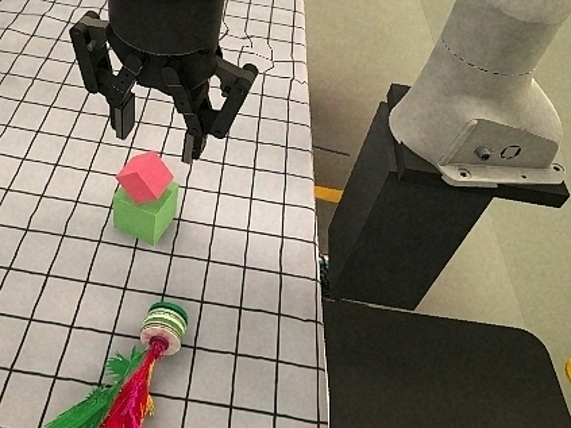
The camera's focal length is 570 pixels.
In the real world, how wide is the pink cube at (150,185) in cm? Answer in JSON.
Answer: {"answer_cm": 4.6}
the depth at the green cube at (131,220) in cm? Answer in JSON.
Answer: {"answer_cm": 58.2}
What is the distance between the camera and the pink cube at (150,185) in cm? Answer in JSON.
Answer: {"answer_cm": 54.2}
